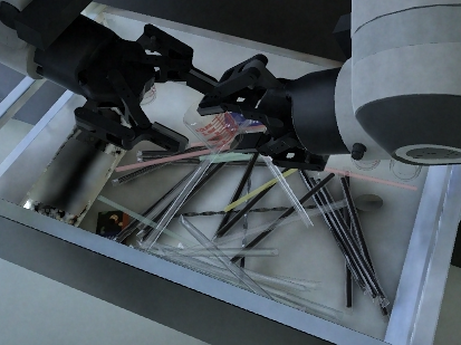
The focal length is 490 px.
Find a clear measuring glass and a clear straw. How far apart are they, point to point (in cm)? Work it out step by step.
Clear measuring glass: at (224, 139), depth ≈ 50.8 cm
Clear straw: at (203, 266), depth ≈ 56.7 cm
Difference in the image plane ≈ 14.9 cm
Depth difference = 56.7 - 50.8 = 5.9 cm
Distance = sqrt(difference in the image plane^2 + depth difference^2) = sqrt(14.9^2 + 5.9^2) = 16.0 cm
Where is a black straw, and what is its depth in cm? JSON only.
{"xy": [124, 178], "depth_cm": 65.8}
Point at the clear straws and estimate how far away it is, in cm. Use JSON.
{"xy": [268, 159], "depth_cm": 64.4}
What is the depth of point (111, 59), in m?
0.499
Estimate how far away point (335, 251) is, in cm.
60.2
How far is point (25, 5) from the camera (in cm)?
42.2
